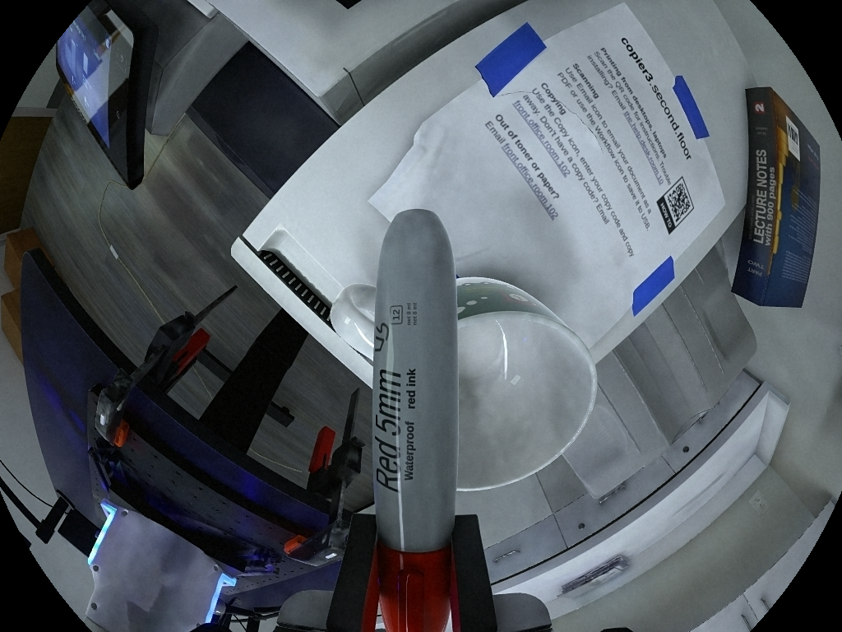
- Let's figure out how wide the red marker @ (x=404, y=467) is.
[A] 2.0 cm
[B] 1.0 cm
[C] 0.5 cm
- A
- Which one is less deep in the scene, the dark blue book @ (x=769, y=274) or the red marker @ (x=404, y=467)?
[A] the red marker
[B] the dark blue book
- A
